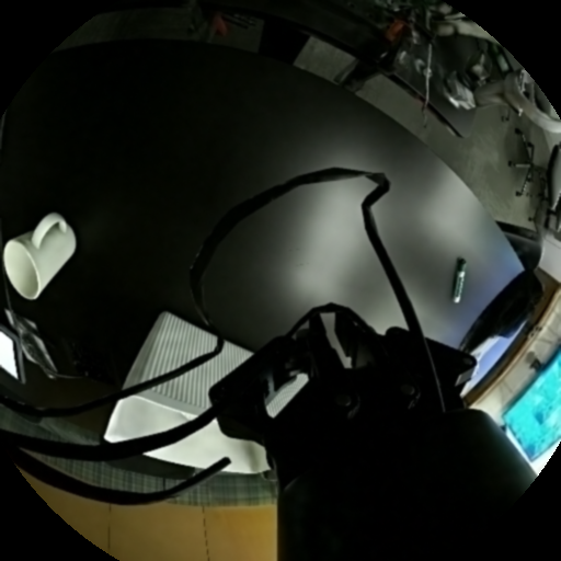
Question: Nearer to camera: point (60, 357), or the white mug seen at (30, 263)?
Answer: white mug seen at (30, 263)

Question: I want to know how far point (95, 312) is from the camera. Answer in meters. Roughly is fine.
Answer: 0.30

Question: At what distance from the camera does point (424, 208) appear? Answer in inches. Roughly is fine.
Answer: 12

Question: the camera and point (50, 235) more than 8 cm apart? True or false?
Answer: True

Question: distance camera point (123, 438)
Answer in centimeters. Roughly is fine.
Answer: 29

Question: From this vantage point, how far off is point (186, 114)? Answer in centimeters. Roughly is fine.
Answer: 20

